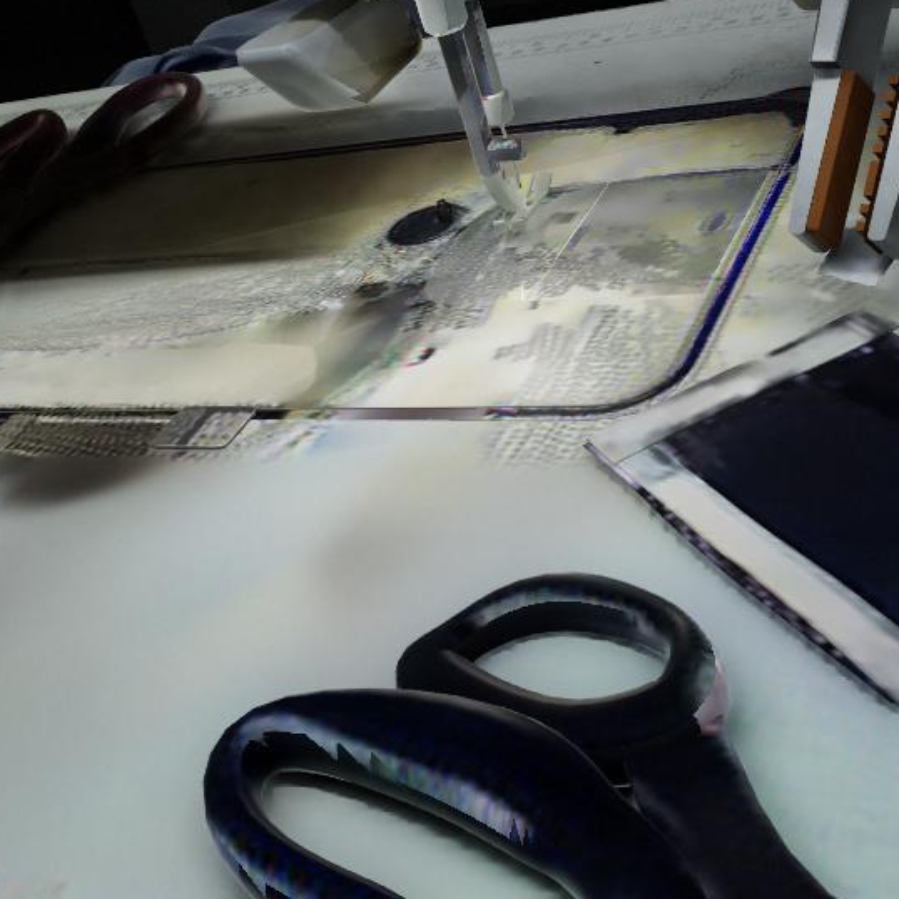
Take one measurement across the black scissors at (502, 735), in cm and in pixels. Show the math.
True span ≈ 9.2 cm
Edge pixels: (220, 735), (730, 735)
Span in the image = 730 - 220 = 510 px
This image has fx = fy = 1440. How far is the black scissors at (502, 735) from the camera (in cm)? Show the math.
Distance from the camera = focal length × true span / span in the image = 1440 × 9.2 / 510 = 26.0 cm
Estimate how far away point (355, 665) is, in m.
0.29
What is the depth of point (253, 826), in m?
0.24
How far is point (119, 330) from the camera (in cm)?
47.1
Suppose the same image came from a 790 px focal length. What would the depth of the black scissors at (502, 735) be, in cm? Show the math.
Distance from the camera = focal length × true span / span in the image = 790 × 9.2 / 510 = 14.3 cm
